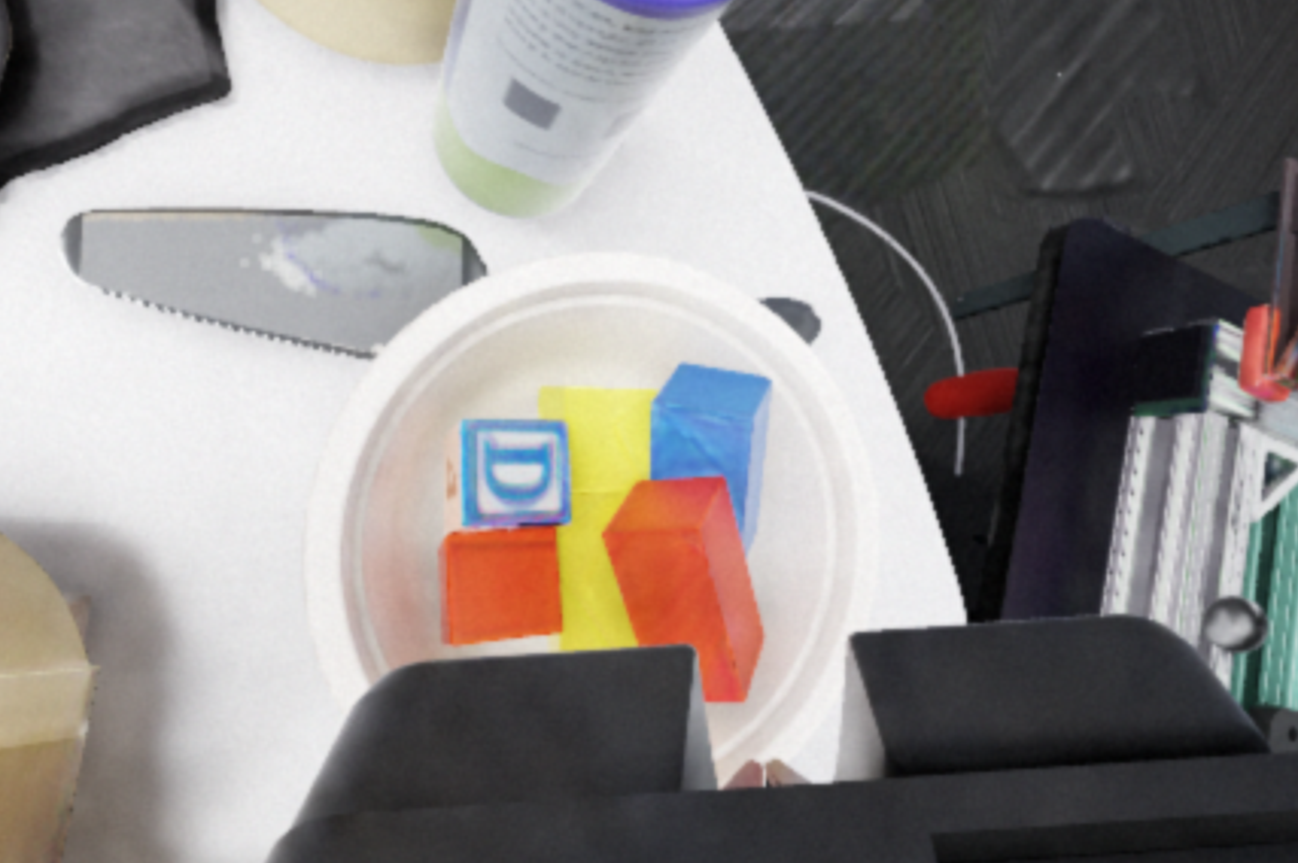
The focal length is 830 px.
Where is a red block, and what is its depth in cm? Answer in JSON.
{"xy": [682, 533], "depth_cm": 21.3}
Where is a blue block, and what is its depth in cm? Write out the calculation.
Location: (709, 433)
Opposite edges: (651, 453), (762, 465)
Apparent span = √((762 − 651)² + (465 − 453)²) = 112 px
Physical span ≈ 3.3 cm
Depth = focal length × physical span ÷ apparent span = 830 × 3.3 ÷ 112 = 24.5 cm
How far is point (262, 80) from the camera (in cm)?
24.0
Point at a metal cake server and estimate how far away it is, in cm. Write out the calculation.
Location: (348, 299)
Opposite edges: (267, 340), (277, 209)
Apparent span = √((277 − 267)² + (340 − 209)²) = 131 px
Physical span ≈ 3.7 cm
Depth = focal length × physical span ÷ apparent span = 830 × 3.7 ÷ 131 = 23.4 cm
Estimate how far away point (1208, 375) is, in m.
0.345
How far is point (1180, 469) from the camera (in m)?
0.347
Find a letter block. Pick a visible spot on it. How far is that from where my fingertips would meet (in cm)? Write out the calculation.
Where the fingertips would meet: at (764, 780), depth ≈ 15.3 cm
Letter block: at (481, 493), depth ≈ 21.5 cm
Forward = object depth − fingertip depth = 21.5 − 15.3 = 6.2 cm
Right of the fingertips ≈ -7.1 cm
Down from the fingertips ≈ -4.8 cm
Total distance = √(forward² + right² + down²) = √(6.2² + (-7.1)² + (-4.8)²) = 10.6 cm
